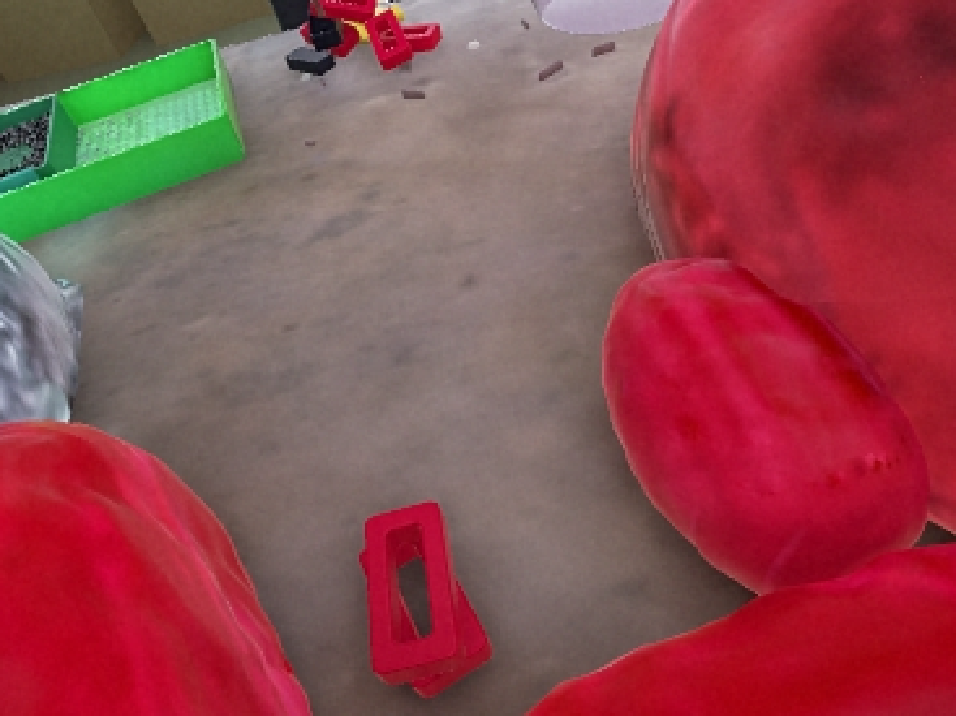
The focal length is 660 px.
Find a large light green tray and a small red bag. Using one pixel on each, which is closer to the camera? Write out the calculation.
Large light green tray: at (128, 141), depth ≈ 46.7 cm
Small red bag: at (774, 402), depth ≈ 15.5 cm
Depths: 15.5 < 46.7
Answer: small red bag
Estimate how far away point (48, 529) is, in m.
0.125
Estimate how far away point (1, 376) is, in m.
0.241
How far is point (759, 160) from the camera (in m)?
0.183
